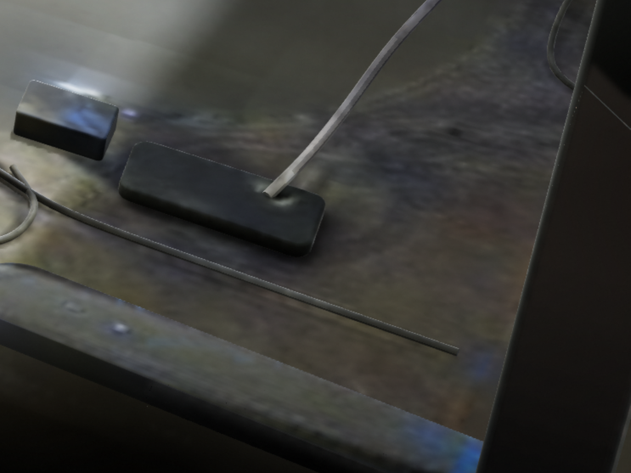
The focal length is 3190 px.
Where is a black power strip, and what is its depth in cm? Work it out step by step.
Pixel: (148, 187)
Edge pixels: (125, 165), (318, 230)
Size in pixels = √((318 − 125)² + (230 − 165)²) = 204 px
Real size ≈ 14.8 cm
Depth = focal length × real size ÷ size in pixels = 3190 × 14.8 ÷ 204 = 231.4 cm
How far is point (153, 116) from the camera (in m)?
2.383
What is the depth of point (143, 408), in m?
2.059
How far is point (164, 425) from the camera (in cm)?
204.6
